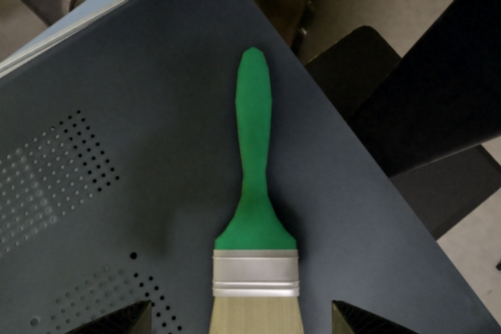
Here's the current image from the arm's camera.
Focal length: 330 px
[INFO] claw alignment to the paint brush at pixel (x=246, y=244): Right 0 in / up 1 in.
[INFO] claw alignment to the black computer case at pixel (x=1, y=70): Left 7 in / up 6 in.
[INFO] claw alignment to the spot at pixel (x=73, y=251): Left 4 in / up 1 in.
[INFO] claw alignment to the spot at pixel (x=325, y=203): Right 2 in / up 2 in.
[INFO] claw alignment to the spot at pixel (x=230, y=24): Left 0 in / up 7 in.
